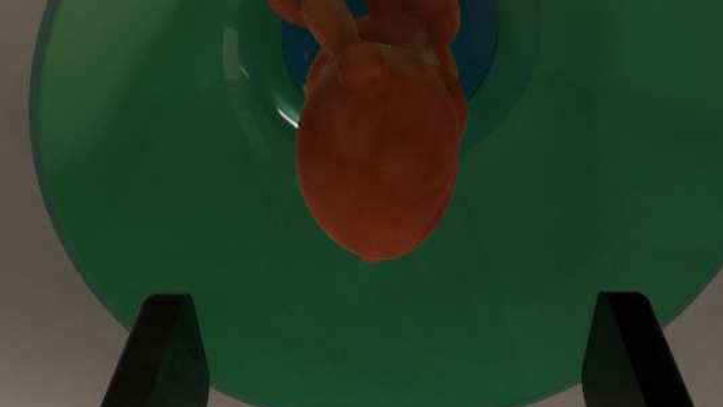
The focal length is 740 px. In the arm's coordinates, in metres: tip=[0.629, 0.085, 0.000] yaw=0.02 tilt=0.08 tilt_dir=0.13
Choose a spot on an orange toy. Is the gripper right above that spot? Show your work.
Orange toy: at (380, 147)
Where the gripper would land: (378, 178)
Error right in the picture: about 0.001 m
Error up in the picture: about 0.006 m
Picture right, in the arm's axes = (cos(yaw), sin(yaw)) = (cos(0.02), sin(0.02)) = (1.000, 0.020)
Picture up, in the arm's axes = (-sin(yaw), cos(yaw)) = (-0.020, 1.000)
Move = error right * picture right + error up * picture up = 0.001 * (1.000, 0.020) + 0.006 * (-0.020, 1.000) = (0.001, 0.006) m
Target = tip + move = (0.629, 0.085) + (0.001, 0.006) = (0.630, 0.091) m
Distance to move = sqrt(0.001^2 + 0.006^2) = 0.006 m
Lined up (within 0.02 m)? 0.006 < 0.02, so yes
